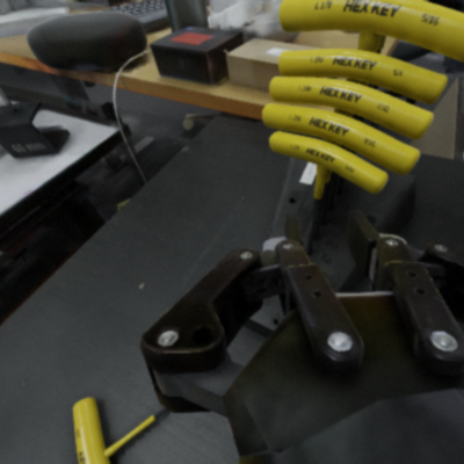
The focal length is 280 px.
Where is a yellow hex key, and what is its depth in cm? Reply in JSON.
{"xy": [361, 70], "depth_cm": 16.8}
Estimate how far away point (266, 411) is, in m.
0.062
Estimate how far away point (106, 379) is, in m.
0.212
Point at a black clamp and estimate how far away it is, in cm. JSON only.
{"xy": [21, 135], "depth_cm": 50.4}
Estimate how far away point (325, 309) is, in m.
0.081
